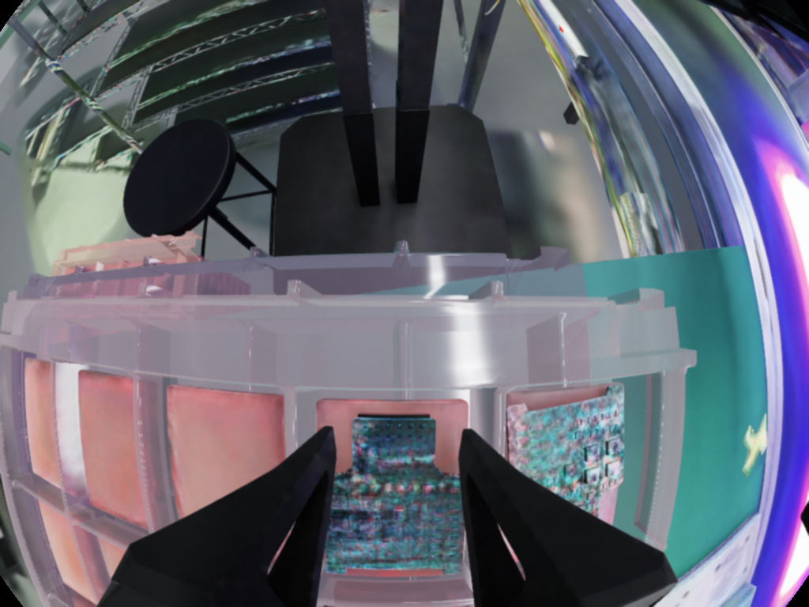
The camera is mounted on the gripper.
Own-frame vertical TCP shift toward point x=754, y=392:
Down.
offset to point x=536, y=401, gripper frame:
Right: 5.5 centimeters, up: 0.0 centimeters and forward: 1.9 centimeters.
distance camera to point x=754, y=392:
16.9 centimeters.
